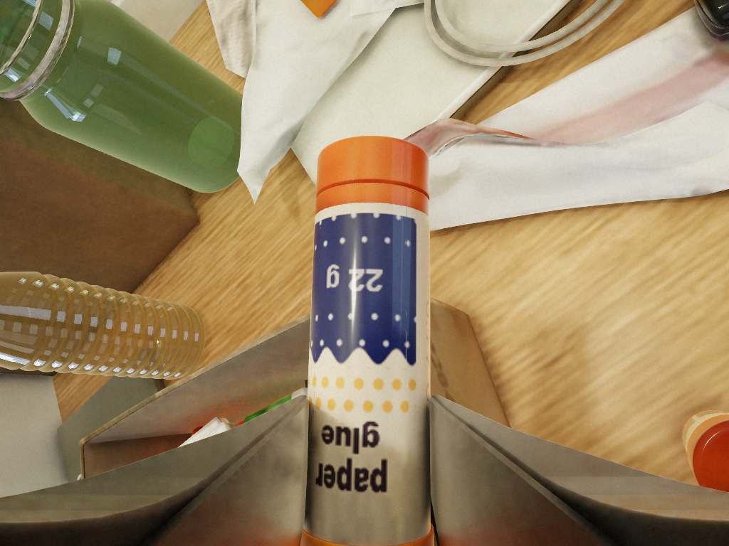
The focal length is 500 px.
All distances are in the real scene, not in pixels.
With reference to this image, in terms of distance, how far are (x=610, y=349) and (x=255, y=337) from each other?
0.764 feet

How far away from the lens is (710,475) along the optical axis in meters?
0.13

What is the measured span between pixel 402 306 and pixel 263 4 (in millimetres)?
401

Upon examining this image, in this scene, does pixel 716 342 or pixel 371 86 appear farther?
pixel 371 86

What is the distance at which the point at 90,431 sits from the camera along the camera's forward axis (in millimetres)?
416

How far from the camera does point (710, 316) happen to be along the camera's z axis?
0.23 meters

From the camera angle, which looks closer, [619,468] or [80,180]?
[619,468]

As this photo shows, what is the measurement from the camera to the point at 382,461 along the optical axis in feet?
0.29

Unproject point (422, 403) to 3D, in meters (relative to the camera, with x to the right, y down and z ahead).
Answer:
(0.011, 0.025, 0.096)

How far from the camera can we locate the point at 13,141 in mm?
299

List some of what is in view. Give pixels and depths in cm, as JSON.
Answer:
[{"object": "amber plastic bottle", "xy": [59, 315], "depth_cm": 28.6}, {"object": "glue stick", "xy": [374, 350], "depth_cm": 9.2}, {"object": "tangled cables", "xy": [598, 21], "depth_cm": 26.8}]

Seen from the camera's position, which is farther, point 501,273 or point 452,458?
point 501,273

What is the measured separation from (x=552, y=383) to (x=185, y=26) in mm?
479

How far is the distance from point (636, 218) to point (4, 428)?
0.49m

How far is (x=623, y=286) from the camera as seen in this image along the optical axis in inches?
9.83

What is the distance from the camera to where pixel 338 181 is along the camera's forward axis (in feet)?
0.33

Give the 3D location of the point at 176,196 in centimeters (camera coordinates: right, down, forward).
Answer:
(-15.7, -6.4, 41.4)

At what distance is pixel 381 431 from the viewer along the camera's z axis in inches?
3.55
